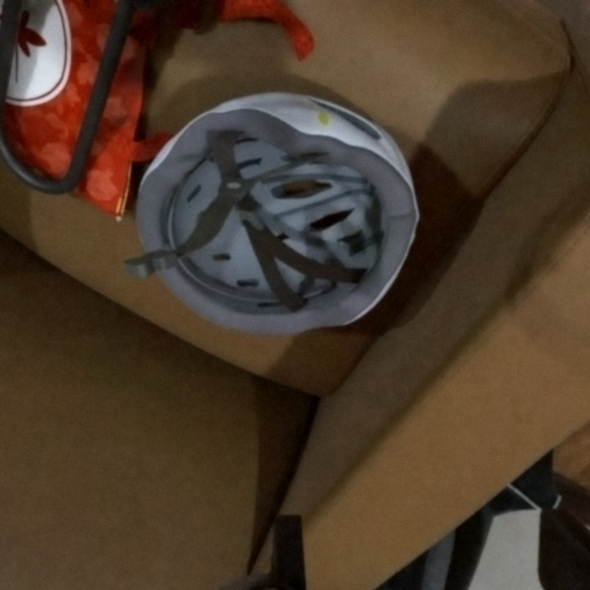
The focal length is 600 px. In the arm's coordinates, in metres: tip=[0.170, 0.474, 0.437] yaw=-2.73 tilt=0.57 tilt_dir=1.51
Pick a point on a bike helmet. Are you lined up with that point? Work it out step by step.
Bike helmet: pixel (211, 216)
Spot straight below the gripper: (477, 98)
Offset right in the picture ≈ -0.150 m
Offset up in the picture ≈ -0.019 m
Picture right, in the arm's axes = (cos(yaw), sin(yaw)) = (cos(-2.73), sin(-2.73)) = (-0.916, -0.400)
Picture up, in the arm's axes = (-sin(yaw), cos(yaw)) = (0.400, -0.916)
Move = offset right × picture right + offset up × picture up = -0.150 × (-0.916, -0.400) + (-0.019) × (0.400, -0.916) = (0.130, 0.077) m
New position = tip + move = (0.170, 0.474) + (0.130, 0.077) = (0.300, 0.551) m
Distance to move = √(0.130² + 0.077²) = 0.151 m
Lined up (within 0.02 m)? 0.151 ≥ 0.02, so no
